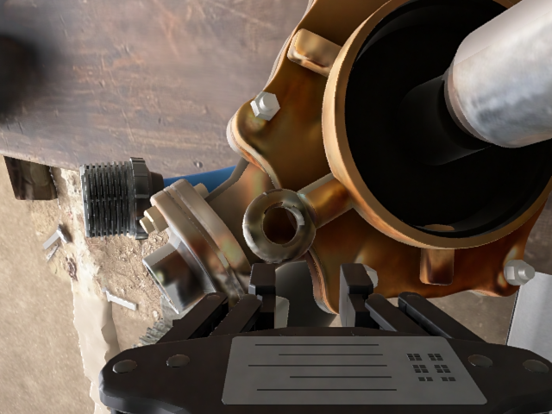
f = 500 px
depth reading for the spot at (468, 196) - 10.8 in.
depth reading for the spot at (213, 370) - 3.8 in.
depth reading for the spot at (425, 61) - 10.8 in.
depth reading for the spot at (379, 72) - 10.4 in.
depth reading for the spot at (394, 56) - 10.5 in.
